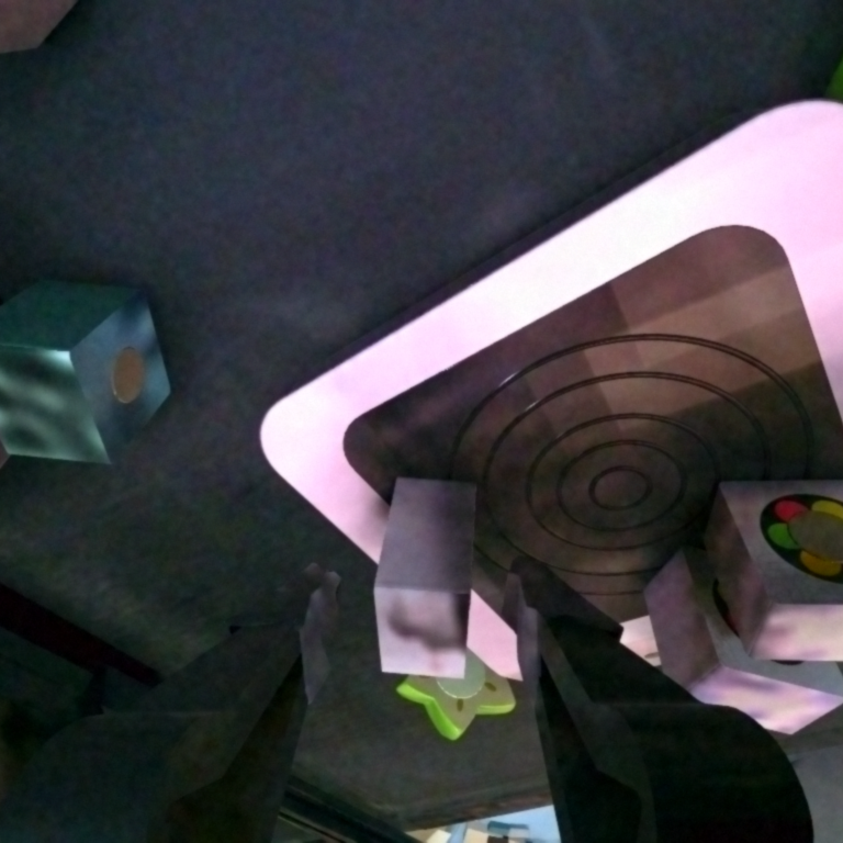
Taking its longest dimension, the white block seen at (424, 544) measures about two inches.
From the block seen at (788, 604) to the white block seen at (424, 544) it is three inches.
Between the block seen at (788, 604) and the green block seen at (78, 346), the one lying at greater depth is the green block.
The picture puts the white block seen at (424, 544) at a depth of five inches.
